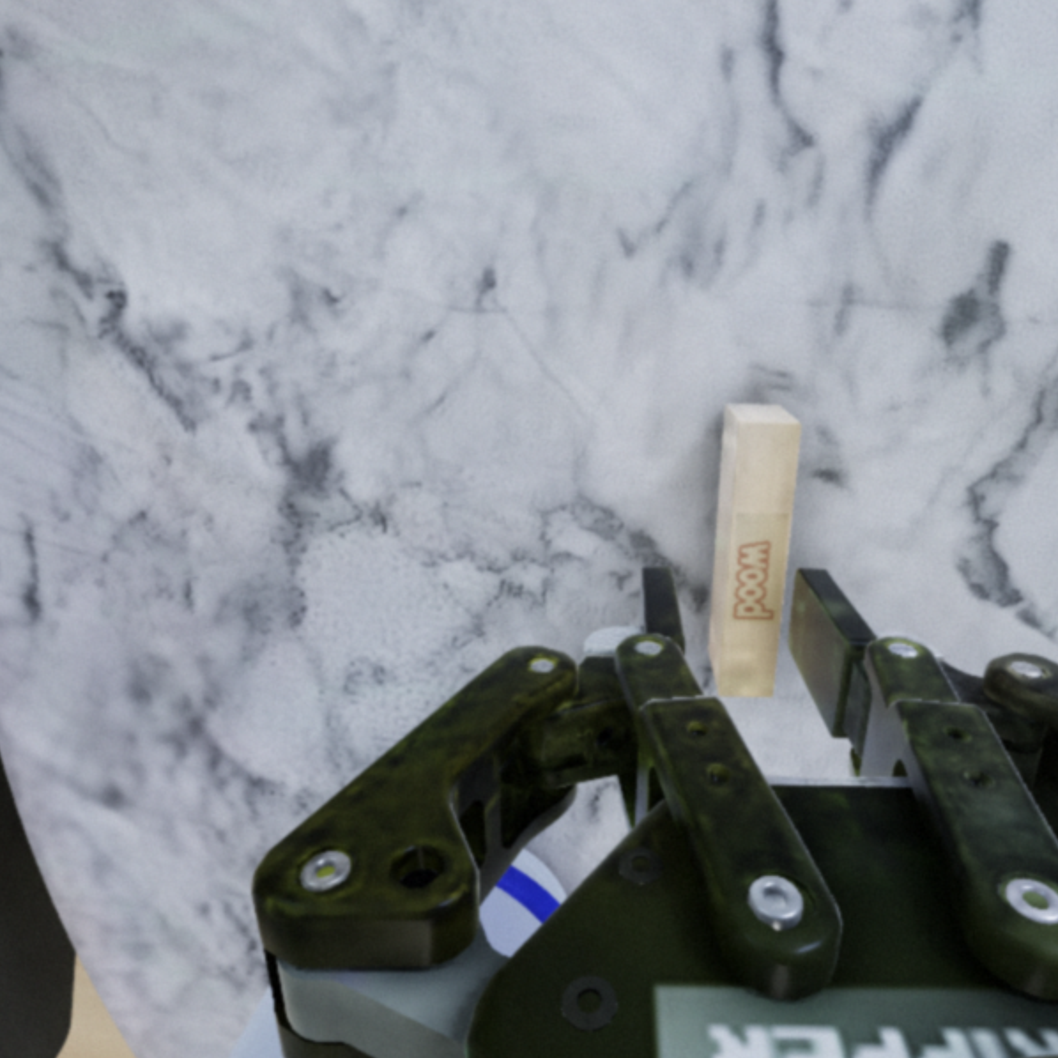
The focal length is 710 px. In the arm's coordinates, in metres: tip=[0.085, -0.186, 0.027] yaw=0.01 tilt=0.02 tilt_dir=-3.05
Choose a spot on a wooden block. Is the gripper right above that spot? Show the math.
Wooden block: pixel (749, 650)
Where the gripper would land: (711, 550)
Offset right in the picture ≈ 0.007 m
Offset up in the picture ≈ -0.018 m
Picture right, in the arm's axes = (cos(yaw), sin(yaw)) = (cos(0.01), sin(0.01)) = (1.000, 0.010)
Picture up, in the arm's axes = (-sin(yaw), cos(yaw)) = (-0.010, 1.000)
Move = offset right × picture right + offset up × picture up = 0.007 × (1.000, 0.010) + (-0.018) × (-0.010, 1.000) = (0.007, -0.018) m
Target = tip + move = (0.085, -0.186) + (0.007, -0.018) = (0.092, -0.204) m
Length of the move = √(0.007² + (-0.018)²) = 0.019 m
Lined up (within 0.02 m)? 0.019 < 0.02, so yes
